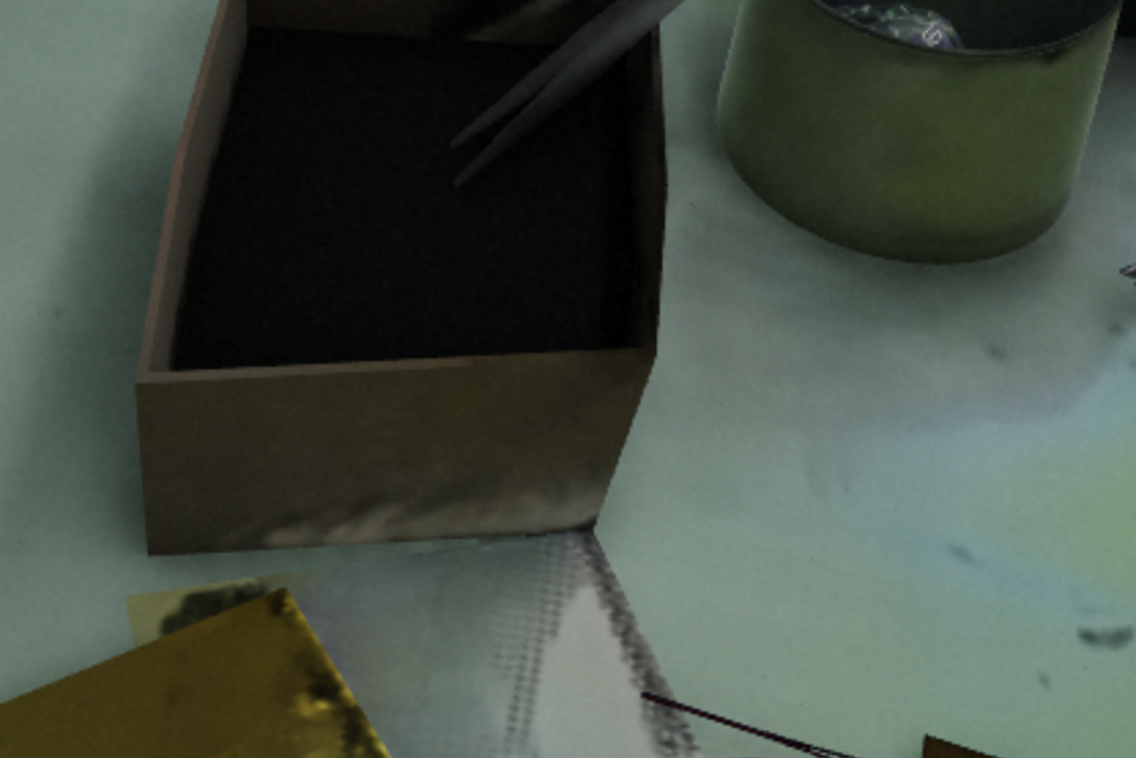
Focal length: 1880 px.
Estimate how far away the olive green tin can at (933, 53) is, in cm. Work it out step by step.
Actual size: about 8.4 cm
Edge pixels: (739, 5), (1097, 94)
Size in the image = sqrt((1097 - 739)^2 + (94 - 5)^2) = 369 px
Distance from the camera = focal length * actual size / size in the image = 1880 * 8.4 / 369 = 42.8 cm
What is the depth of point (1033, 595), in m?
0.382
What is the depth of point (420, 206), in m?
0.408
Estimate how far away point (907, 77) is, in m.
0.415
